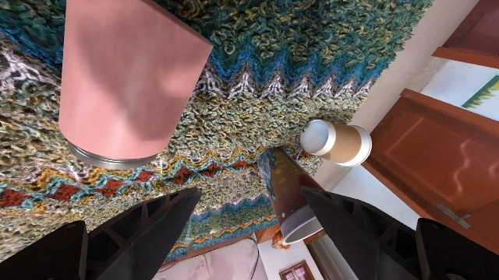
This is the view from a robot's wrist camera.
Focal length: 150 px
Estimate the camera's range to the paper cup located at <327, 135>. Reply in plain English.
It's about 8.4 inches away.
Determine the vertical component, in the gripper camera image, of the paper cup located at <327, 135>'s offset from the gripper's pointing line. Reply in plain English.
The paper cup located at <327, 135> is 1.2 inches up.
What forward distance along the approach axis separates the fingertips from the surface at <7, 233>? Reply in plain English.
2.0 inches or so.
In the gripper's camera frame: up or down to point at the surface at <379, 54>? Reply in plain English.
The answer is up.
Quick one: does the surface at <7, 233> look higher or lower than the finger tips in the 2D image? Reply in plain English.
In the 2D image, the surface at <7, 233> appears lower than the finger tips.
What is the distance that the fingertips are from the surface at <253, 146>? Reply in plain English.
4.7 inches away.
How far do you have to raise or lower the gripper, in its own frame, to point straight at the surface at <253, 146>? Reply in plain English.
The TCP, moving up or down in the end effector's frame to center on the surface at <253, 146>, needs to go 0.4 inches up.
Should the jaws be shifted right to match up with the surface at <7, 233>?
no
